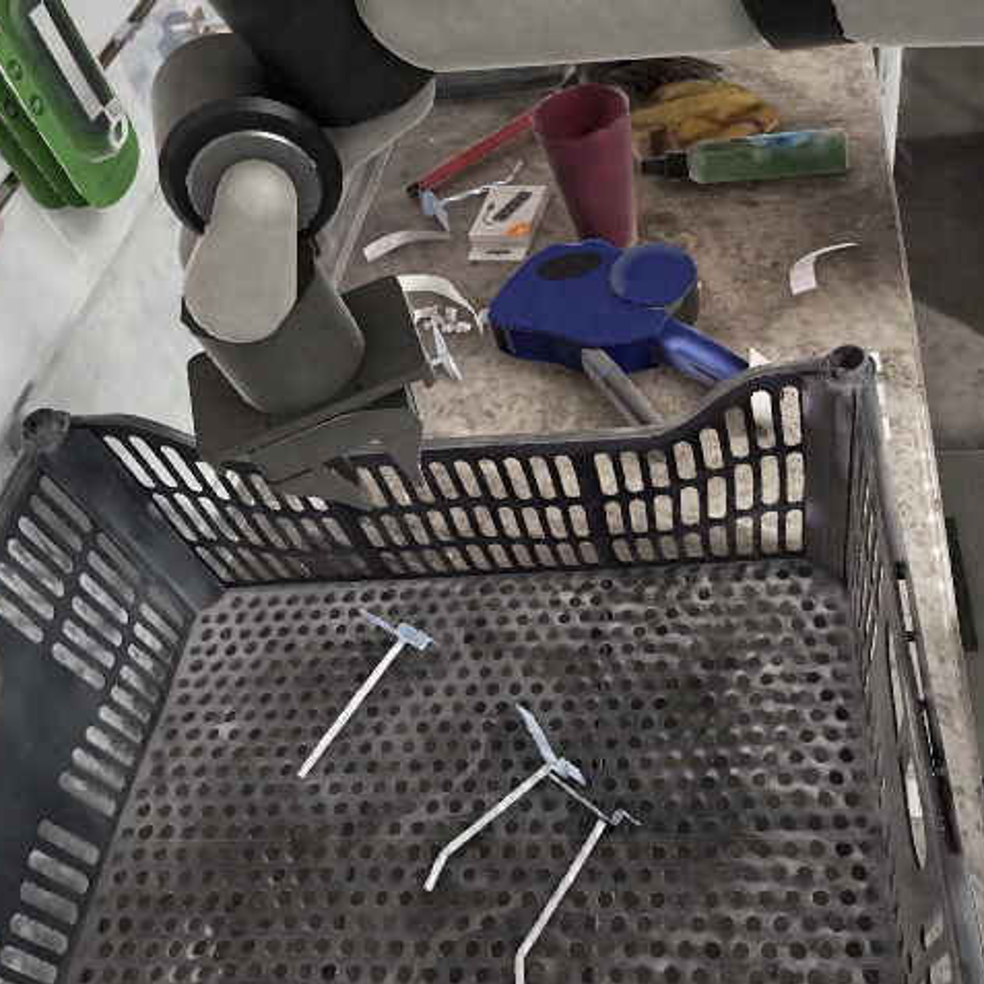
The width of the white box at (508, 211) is 0.063 metres.
